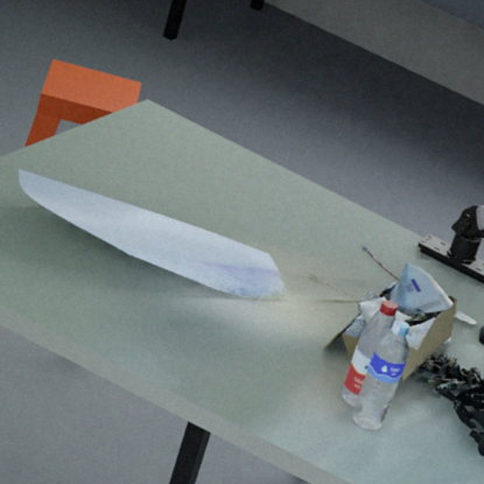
Q1. I need the width of the clear water bottle at (378, 390).
A1. ~0.06 m

Q2. For this image, determine the depth of the clear water bottle at (378, 390).
A2. ~3.11 m

